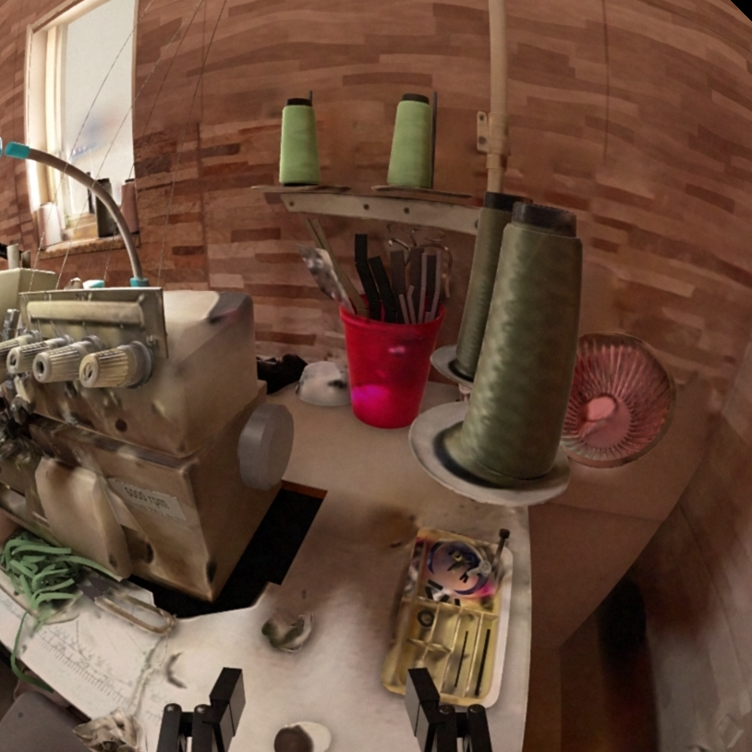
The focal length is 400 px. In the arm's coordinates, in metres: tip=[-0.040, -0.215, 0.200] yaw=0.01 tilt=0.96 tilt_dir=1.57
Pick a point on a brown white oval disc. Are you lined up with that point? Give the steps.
Brown white oval disc: at (309, 744)
Where the gripper would land if it went straight down: (323, 742)
Gap right in the image ~ -0.009 m
Gap up in the image ~ -0.001 m
Image right, in the arm's axes = (cos(yaw), sin(yaw)) = (cos(0.01), sin(0.01)) = (1.000, 0.010)
Image up, in the arm's axes = (-sin(yaw), cos(yaw)) = (-0.010, 1.000)
Move = gap right * image right + gap up * image up = -0.009 * (1.000, 0.010) + (-0.001) * (-0.010, 1.000) = (-0.009, -0.001) m
Target = tip + move = (-0.040, -0.215) + (-0.009, -0.001) = (-0.049, -0.216) m
Distance to move = sqrt((-0.009)**2 + (-0.001)**2) = 0.009 m
Lined up (within 0.02 m)? 0.009 < 0.02, so yes
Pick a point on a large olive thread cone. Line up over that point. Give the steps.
Large olive thread cone: at (519, 410)
Where the gripper would land if it went straight down: (323, 742)
Gap right in the image ~ 0.115 m
Gap up in the image ~ 0.140 m
Image right, in the arm's axes = (cos(yaw), sin(yaw)) = (cos(0.01), sin(0.01)) = (1.000, 0.010)
Image up, in the arm's axes = (-sin(yaw), cos(yaw)) = (-0.010, 1.000)
Move = gap right * image right + gap up * image up = 0.115 * (1.000, 0.010) + 0.140 * (-0.010, 1.000) = (0.114, 0.141) m
Target = tip + move = (-0.040, -0.215) + (0.114, 0.141) = (0.074, -0.074) m
Distance to move = sqrt(0.114**2 + 0.141**2) = 0.181 m
Already lined up (within 0.02 m)? 0.181 >= 0.02, so no
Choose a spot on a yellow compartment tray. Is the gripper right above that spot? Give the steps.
Yellow compartment tray: at (478, 631)
Where the gripper would land if it went straight down: (323, 742)
Gap right in the image ~ 0.109 m
Gap up in the image ~ 0.071 m
Image right, in the arm's axes = (cos(yaw), sin(yaw)) = (cos(0.01), sin(0.01)) = (1.000, 0.010)
Image up, in the arm's axes = (-sin(yaw), cos(yaw)) = (-0.010, 1.000)
Move = gap right * image right + gap up * image up = 0.109 * (1.000, 0.010) + 0.071 * (-0.010, 1.000) = (0.108, 0.072) m
Target = tip + move = (-0.040, -0.215) + (0.108, 0.072) = (0.068, -0.143) m
Distance to move = sqrt(0.108**2 + 0.072**2) = 0.130 m
Lined up (within 0.02 m)? 0.130 >= 0.02, so no
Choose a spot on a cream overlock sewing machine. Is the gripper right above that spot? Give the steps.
Cream overlock sewing machine: at (223, 467)
Where the gripper would land if it went straight down: (323, 742)
Gap right in the image ~ -0.069 m
Gap up in the image ~ 0.153 m
Image right, in the arm's axes = (cos(yaw), sin(yaw)) = (cos(0.01), sin(0.01)) = (1.000, 0.010)
Image up, in the arm's axes = (-sin(yaw), cos(yaw)) = (-0.010, 1.000)
Move = gap right * image right + gap up * image up = -0.069 * (1.000, 0.010) + 0.153 * (-0.010, 1.000) = (-0.071, 0.152) m
Target = tip + move = (-0.040, -0.215) + (-0.071, 0.152) = (-0.111, -0.063) m
Distance to move = sqrt((-0.071)**2 + 0.152**2) = 0.168 m
Lined up (within 0.02 m)? 0.168 >= 0.02, so no
